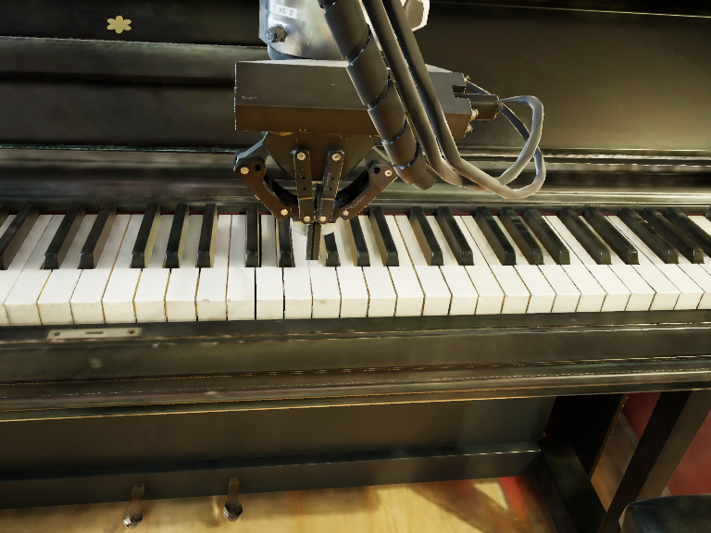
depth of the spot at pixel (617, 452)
1347 mm
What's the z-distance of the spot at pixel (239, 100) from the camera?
354 mm
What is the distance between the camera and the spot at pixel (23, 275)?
515 mm
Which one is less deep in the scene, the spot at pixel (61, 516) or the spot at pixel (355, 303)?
the spot at pixel (355, 303)
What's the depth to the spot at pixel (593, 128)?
647 mm
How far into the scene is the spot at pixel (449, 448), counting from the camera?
1249 mm
